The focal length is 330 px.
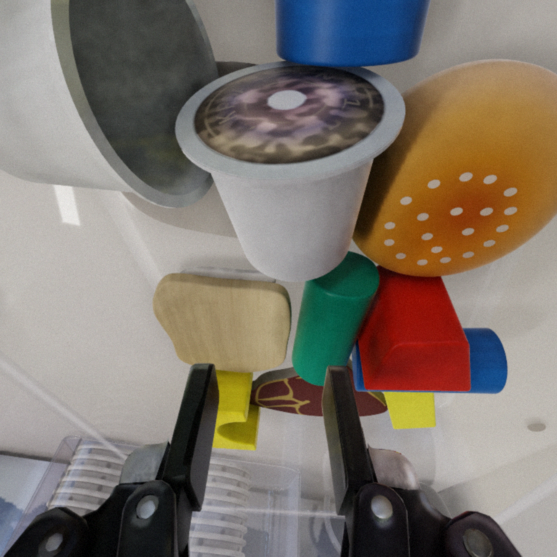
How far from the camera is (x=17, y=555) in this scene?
68 mm

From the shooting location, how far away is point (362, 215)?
10.4cm

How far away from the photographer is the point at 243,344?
16.7 cm

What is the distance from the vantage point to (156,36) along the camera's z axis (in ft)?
0.275

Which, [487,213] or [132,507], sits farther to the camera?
[487,213]

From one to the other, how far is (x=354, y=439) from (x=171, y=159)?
0.309 feet

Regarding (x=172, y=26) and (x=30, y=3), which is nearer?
(x=30, y=3)

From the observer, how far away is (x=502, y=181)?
90mm

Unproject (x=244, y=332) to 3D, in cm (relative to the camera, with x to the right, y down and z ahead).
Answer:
(-1.6, 2.6, 16.0)

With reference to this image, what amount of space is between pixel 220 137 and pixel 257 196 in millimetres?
14

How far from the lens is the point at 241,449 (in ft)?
0.715

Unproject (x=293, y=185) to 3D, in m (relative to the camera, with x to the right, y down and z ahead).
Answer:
(0.003, -0.018, 0.064)

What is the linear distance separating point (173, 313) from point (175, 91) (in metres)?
0.094

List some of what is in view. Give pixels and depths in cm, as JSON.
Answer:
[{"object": "coffee pod", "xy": [261, 143], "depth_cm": 6.4}]

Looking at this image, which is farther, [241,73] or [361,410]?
[361,410]

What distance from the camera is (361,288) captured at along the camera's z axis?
0.386 ft

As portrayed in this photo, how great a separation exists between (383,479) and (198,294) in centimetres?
9.8

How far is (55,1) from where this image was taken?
4.8 cm
